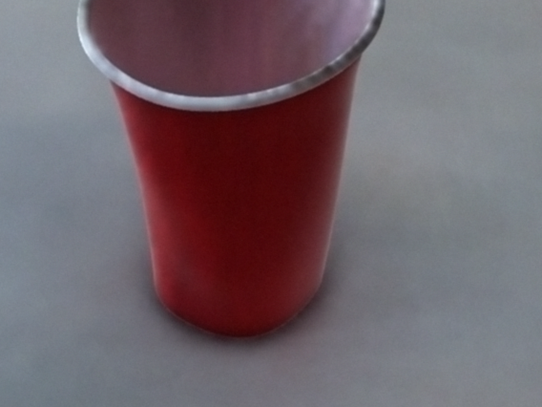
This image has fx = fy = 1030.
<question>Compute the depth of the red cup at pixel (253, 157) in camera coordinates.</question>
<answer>About 302 millimetres.</answer>
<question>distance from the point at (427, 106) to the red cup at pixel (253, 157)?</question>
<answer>About 189 millimetres.</answer>
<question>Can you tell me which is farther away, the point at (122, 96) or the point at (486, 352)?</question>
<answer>The point at (486, 352).</answer>
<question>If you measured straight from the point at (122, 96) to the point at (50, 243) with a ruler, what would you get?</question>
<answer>About 118 millimetres.</answer>
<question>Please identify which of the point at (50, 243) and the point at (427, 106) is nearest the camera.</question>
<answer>The point at (50, 243).</answer>
